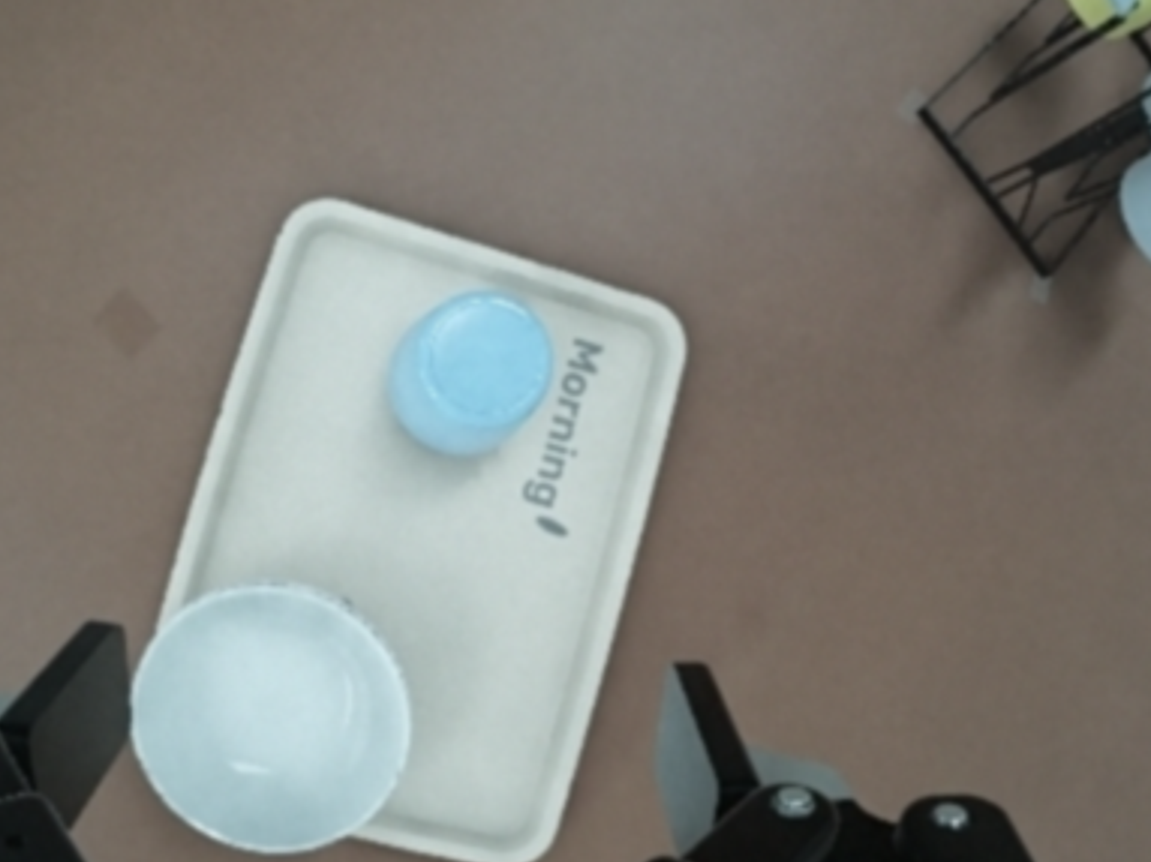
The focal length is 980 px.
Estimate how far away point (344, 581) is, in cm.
44.8
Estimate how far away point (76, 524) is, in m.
0.432
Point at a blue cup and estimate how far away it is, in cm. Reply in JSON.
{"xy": [446, 391], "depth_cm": 39.6}
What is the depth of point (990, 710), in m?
0.499
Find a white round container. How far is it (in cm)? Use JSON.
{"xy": [290, 668], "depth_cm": 42.0}
